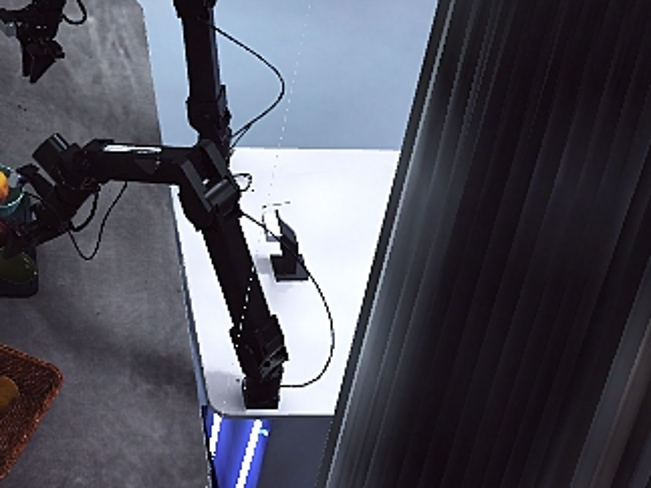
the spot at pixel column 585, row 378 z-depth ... 2.8m.
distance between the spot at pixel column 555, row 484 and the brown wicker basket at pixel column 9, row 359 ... 1.5m.
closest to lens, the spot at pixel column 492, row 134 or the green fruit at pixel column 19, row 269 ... The spot at pixel column 492, row 134.
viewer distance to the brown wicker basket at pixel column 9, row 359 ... 4.2m.
